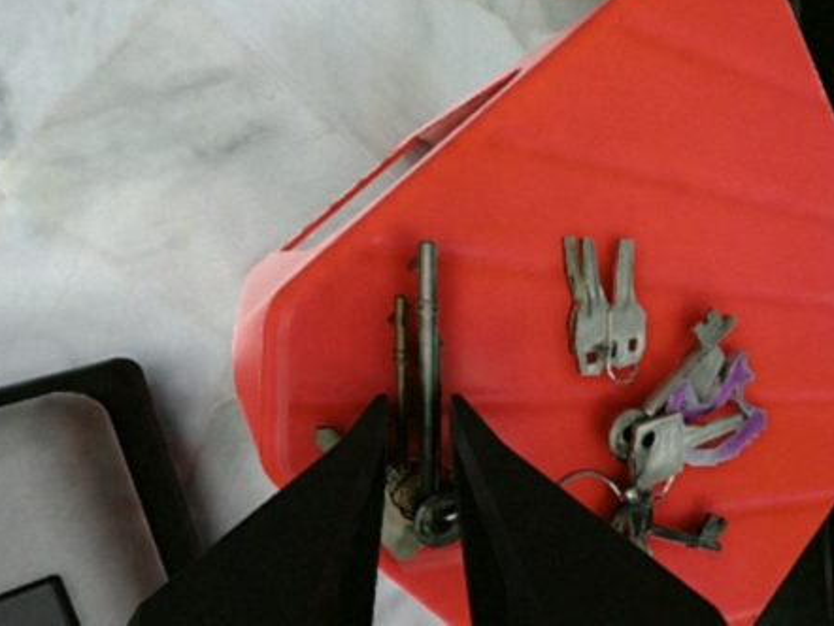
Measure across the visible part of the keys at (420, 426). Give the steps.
Actual span ≈ 9.2 cm
Endpoints: (420, 241), (420, 546)
Apparent span = 546 - 241 = 305 px
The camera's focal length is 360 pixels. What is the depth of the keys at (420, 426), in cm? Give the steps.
Depth = focal length * actual span / apparent span = 360 * 9.2 / 305 = 10.9 cm
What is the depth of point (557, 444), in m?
0.14
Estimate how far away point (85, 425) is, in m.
0.32
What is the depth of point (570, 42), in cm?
12.7
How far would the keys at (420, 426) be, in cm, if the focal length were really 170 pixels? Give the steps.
Depth = focal length * actual span / apparent span = 170 * 9.2 / 305 = 5.1 cm
